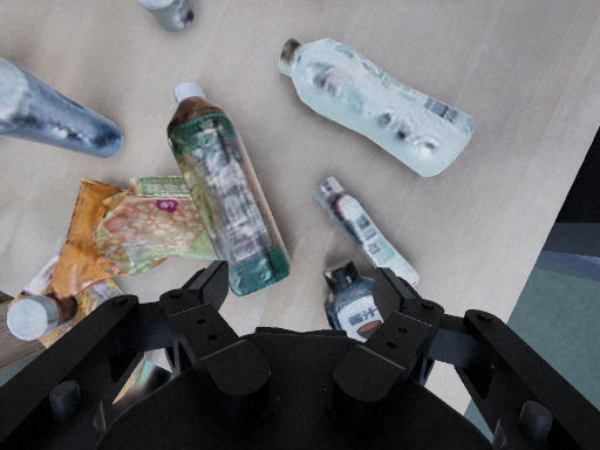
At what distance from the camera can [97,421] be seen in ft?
0.201

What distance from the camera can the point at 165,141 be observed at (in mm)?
290

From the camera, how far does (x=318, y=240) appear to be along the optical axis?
0.933 ft

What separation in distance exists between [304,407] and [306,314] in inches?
9.35

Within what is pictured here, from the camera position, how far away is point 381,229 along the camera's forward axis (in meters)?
0.281

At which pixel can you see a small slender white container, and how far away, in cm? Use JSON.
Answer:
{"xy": [354, 222], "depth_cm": 25.4}

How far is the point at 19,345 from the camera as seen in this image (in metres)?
0.680

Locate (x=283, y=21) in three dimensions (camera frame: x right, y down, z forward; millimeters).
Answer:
(-19, -229, 282)

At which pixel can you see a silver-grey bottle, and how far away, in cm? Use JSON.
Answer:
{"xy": [38, 101], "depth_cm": 19.5}

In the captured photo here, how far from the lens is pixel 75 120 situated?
0.751ft

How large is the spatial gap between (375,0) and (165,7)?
8.76 inches

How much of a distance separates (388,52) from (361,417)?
0.335 metres

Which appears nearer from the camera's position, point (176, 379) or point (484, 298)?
point (176, 379)

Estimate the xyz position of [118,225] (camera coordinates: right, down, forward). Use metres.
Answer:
(-0.168, 0.001, 0.231)

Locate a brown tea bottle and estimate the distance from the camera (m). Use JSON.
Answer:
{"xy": [192, 144], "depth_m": 0.223}

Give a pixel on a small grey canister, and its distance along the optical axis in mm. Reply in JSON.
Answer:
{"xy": [178, 13], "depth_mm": 265}

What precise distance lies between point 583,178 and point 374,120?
1.088 feet

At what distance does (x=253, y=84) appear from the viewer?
28.4cm

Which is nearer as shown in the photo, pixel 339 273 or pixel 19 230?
pixel 339 273

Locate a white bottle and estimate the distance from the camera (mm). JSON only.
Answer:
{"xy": [425, 141], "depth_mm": 221}

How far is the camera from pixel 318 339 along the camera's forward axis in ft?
0.261
